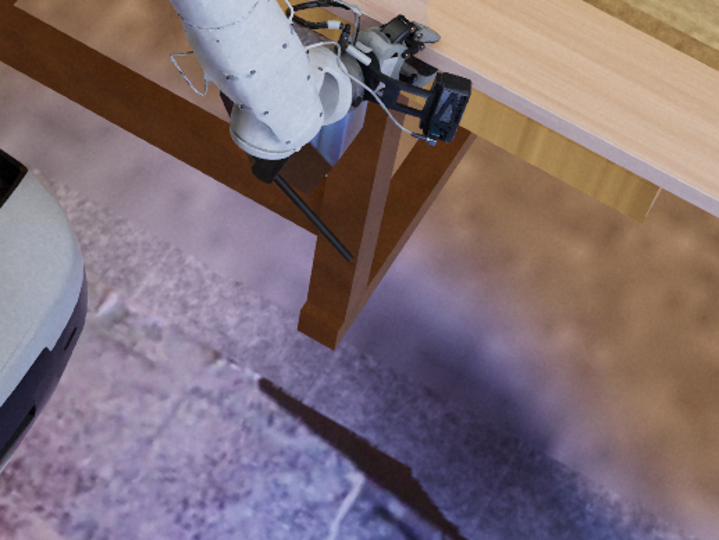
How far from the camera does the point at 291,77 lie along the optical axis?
154.4 cm

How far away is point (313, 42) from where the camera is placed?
1.917 meters

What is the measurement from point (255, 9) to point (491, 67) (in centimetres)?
41.0

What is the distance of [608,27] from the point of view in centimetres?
193.5

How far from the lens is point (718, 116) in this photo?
1.859 meters

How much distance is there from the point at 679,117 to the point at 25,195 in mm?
1008

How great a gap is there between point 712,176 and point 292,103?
488 mm

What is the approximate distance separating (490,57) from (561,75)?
0.274 feet

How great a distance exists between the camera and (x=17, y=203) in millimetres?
2379

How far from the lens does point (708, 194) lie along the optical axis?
1.738 meters

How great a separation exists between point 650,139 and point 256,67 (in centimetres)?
49.6

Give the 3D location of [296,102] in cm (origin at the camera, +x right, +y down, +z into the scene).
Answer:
(-5.9, -15.9, 157.6)

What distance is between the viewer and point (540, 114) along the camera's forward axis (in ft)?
5.823

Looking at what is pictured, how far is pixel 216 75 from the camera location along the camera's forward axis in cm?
153.9

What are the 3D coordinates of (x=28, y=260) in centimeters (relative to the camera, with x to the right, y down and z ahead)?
(-45.9, -1.2, 233.1)

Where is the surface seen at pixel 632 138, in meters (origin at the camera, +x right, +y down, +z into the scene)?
(0.295, -0.143, 1.775)

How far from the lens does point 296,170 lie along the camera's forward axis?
6.848ft
